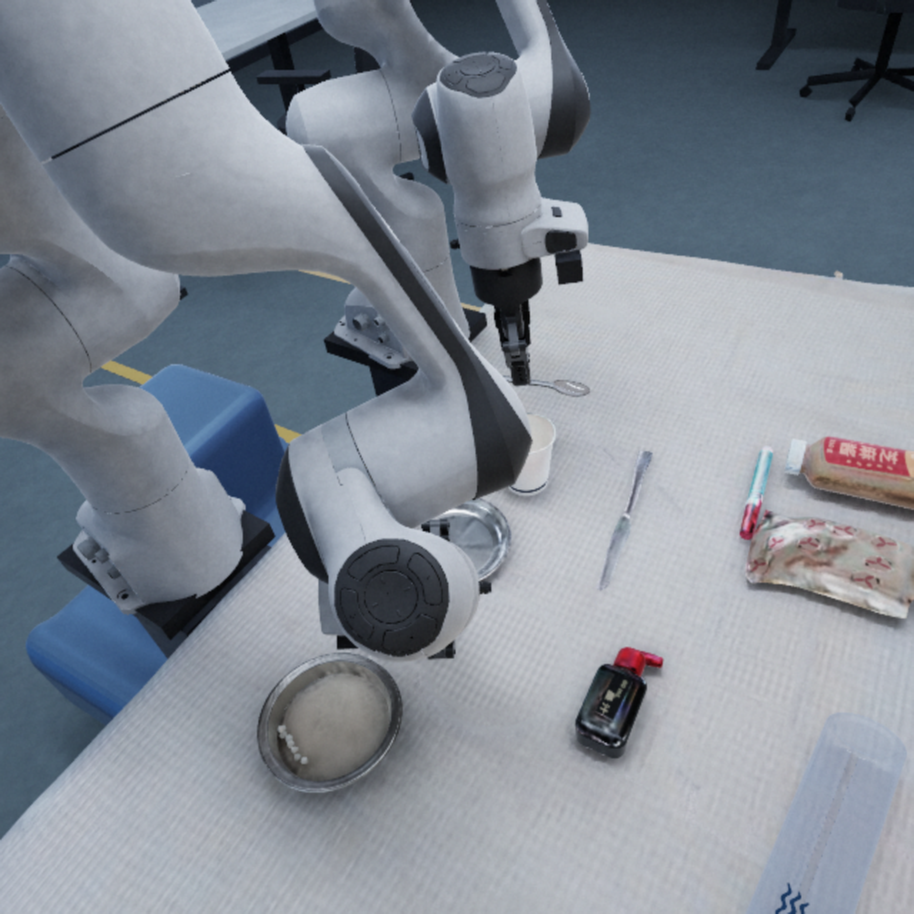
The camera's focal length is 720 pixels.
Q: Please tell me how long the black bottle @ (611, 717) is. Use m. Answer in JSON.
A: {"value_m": 0.081}
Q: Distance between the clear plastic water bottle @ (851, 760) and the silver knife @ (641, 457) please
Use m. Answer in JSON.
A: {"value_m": 0.426}
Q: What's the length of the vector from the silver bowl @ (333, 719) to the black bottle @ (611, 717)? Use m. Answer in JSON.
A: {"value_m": 0.263}
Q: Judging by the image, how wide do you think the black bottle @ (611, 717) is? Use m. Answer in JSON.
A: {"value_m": 0.049}
